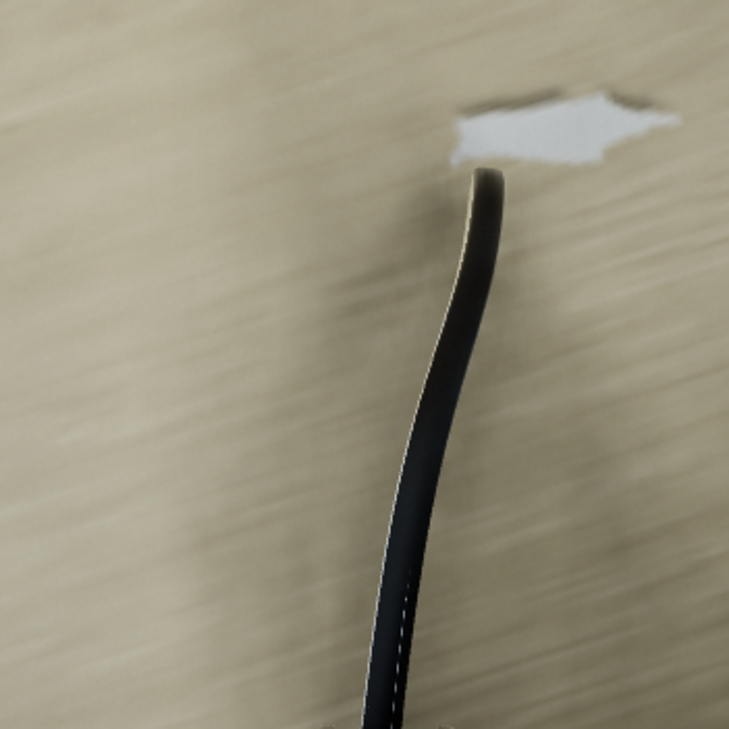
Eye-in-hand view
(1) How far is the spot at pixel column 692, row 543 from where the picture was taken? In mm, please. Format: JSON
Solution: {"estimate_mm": 158}
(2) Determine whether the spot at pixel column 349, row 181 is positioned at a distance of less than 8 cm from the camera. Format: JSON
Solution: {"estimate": false}
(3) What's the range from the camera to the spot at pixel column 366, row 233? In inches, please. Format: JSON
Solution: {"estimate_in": 6.1}
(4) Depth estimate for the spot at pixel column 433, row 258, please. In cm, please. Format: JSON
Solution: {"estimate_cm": 15.6}
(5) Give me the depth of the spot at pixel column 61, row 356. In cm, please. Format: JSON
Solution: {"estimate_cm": 15.4}
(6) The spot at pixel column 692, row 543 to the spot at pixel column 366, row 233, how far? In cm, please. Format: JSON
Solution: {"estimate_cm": 5.6}
